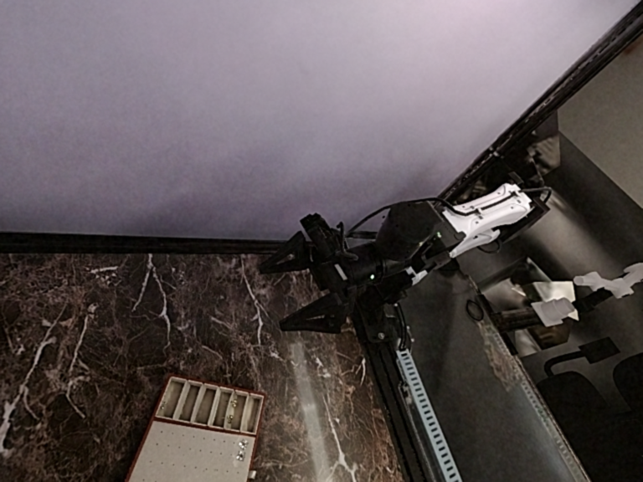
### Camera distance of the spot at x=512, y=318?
932 millimeters from the camera.

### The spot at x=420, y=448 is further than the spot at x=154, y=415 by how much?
Around 162 millimeters, I think.

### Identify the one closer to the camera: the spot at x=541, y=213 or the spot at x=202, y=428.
The spot at x=202, y=428, I think.

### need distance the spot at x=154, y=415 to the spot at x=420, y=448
Close to 484 millimeters.

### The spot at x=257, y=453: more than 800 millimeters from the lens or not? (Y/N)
N.

